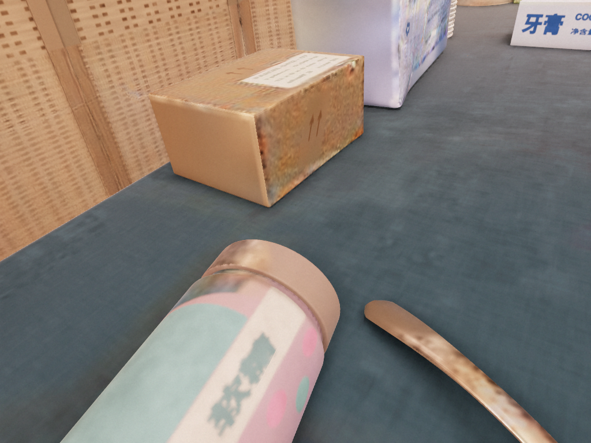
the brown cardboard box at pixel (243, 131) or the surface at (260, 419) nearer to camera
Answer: The surface at (260, 419), by the look of it.
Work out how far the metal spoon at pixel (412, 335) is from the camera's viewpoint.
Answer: 5.3 inches, roughly.
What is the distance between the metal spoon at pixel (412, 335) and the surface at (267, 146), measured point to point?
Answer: Approximately 4.8 inches.
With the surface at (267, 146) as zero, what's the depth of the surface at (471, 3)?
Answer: Something like 18.7 inches.
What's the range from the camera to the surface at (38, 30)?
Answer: Roughly 28.3 inches from the viewpoint.
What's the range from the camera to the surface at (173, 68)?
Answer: Maybe 38.2 inches.
